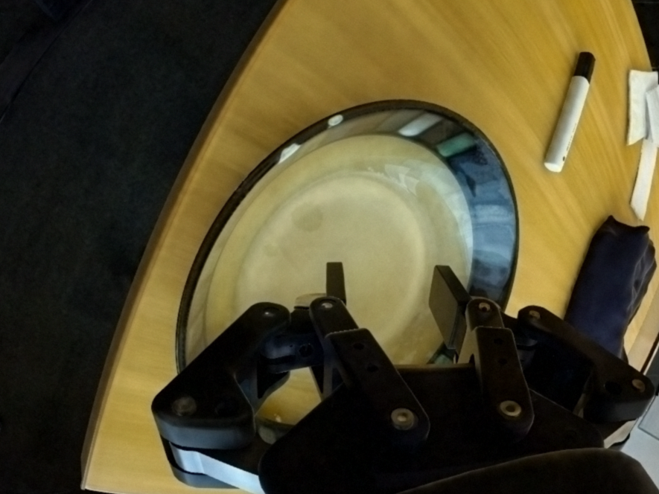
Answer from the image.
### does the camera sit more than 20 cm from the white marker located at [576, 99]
Yes.

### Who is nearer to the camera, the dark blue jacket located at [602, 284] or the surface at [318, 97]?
The surface at [318, 97].

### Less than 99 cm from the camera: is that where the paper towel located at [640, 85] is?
Yes.

